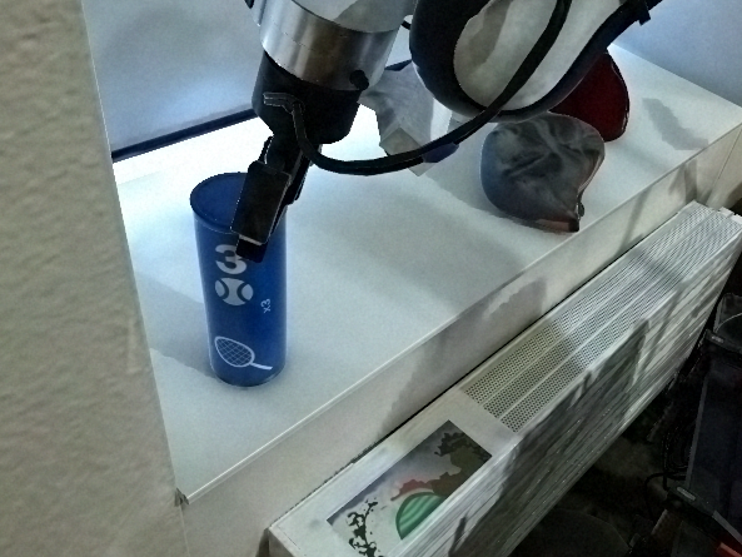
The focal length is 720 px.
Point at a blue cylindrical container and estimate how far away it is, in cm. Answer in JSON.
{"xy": [254, 353], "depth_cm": 67.6}
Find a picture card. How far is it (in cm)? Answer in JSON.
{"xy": [391, 502], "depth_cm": 82.5}
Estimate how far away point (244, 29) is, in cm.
92.5
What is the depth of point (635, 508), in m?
1.594
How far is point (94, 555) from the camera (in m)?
0.578
